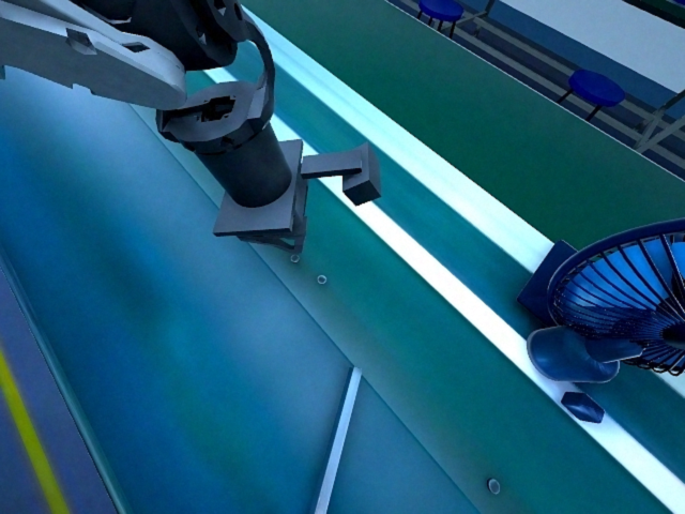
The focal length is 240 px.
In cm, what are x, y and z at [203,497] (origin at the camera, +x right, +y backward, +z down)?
(-13.2, -22.8, 22.9)

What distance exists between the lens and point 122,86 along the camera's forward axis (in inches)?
4.04

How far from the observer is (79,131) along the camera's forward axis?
0.398 meters

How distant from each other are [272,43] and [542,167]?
68.1 cm

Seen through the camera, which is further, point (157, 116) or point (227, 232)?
point (227, 232)

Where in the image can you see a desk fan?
(635, 295)

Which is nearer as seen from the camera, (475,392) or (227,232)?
(227,232)

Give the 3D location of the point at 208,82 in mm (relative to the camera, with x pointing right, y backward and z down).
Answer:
(-275, -492, -357)

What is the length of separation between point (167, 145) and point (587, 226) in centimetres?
76.8

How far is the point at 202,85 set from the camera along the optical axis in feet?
1.598

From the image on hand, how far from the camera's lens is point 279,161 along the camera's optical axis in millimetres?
185

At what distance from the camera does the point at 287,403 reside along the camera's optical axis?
0.269 metres

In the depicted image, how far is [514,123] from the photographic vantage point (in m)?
0.567

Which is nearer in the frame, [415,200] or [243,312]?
[243,312]

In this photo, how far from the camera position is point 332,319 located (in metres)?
0.316

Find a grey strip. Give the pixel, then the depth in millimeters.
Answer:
[354,381], 256 millimeters

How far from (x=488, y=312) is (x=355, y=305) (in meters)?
0.194

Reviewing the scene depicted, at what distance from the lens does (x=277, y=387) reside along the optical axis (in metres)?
0.275

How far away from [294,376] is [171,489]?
14.4 centimetres
